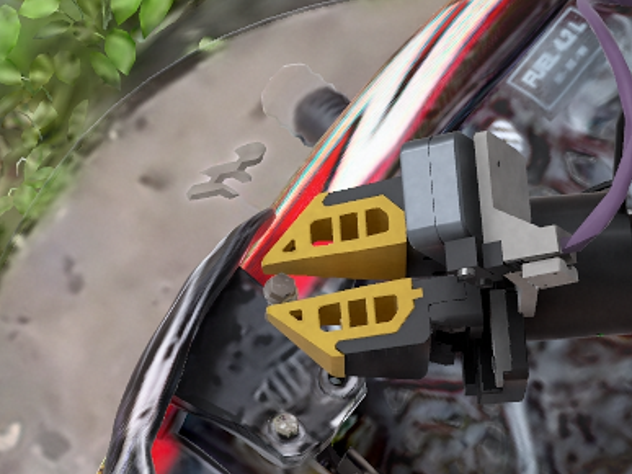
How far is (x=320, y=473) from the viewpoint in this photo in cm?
136.4

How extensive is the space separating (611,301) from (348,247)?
0.104 metres

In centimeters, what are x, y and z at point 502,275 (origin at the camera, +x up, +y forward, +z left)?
(-1.4, 119.1, -6.9)

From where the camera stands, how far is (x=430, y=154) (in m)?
1.184

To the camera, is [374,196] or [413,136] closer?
[374,196]

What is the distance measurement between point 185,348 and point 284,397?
5.4cm

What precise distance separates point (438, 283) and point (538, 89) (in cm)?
26.8

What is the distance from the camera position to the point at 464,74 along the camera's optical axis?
59.09 inches

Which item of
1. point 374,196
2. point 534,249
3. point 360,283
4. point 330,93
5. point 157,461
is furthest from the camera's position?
point 330,93

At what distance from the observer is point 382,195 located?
1.250 m

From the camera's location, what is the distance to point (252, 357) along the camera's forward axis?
1.375 m

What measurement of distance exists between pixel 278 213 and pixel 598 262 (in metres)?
0.261

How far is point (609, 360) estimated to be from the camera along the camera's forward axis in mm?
1429

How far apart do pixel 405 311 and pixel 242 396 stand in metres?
0.149

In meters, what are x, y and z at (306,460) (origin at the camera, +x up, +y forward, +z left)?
(-0.095, 1.364, 0.004)

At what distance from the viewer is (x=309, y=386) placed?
1.373 meters

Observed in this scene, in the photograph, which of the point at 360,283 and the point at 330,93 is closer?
the point at 360,283

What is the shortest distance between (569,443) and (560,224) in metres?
0.191

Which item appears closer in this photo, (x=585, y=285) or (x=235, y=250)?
(x=585, y=285)

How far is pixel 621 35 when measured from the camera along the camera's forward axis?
1498mm

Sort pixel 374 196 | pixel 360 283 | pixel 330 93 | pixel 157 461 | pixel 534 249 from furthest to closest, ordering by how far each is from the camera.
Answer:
1. pixel 330 93
2. pixel 360 283
3. pixel 157 461
4. pixel 374 196
5. pixel 534 249

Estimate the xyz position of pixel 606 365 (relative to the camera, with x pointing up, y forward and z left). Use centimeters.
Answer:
(-5.7, 142.7, -12.9)

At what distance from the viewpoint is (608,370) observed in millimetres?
1426
